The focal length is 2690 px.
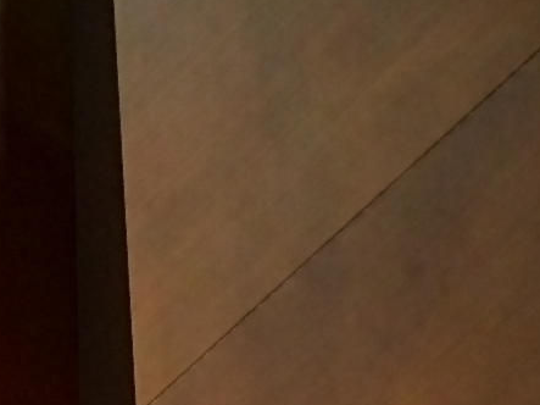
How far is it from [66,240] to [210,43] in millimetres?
242

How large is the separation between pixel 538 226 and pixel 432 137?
0.355ft

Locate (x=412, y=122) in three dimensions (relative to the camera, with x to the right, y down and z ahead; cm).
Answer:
(5.2, -2.9, 98.8)

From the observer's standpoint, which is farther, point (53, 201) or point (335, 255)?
point (53, 201)

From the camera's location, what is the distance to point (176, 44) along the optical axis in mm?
1229

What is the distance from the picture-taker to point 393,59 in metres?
1.04

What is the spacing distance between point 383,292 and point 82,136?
2.008 ft

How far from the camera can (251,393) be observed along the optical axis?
0.95 meters

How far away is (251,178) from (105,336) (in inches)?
10.33

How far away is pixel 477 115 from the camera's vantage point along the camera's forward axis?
95.2cm

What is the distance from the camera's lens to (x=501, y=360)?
83.2 centimetres

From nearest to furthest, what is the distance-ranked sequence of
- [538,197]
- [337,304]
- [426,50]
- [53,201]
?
[538,197] < [337,304] < [426,50] < [53,201]

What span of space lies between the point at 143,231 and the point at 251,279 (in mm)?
121

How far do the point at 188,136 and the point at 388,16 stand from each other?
4.86 inches

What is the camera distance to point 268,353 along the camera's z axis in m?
0.96

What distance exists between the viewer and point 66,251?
1.40 meters

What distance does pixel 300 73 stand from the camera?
43.18 inches

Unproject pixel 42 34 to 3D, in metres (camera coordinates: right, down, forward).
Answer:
(-0.135, -0.100, 1.599)

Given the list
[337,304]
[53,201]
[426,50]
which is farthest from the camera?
[53,201]

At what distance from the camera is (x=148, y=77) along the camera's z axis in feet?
4.03

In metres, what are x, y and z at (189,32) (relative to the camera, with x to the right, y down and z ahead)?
(-0.037, -0.077, 1.226)

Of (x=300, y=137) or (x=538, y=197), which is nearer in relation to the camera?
(x=538, y=197)
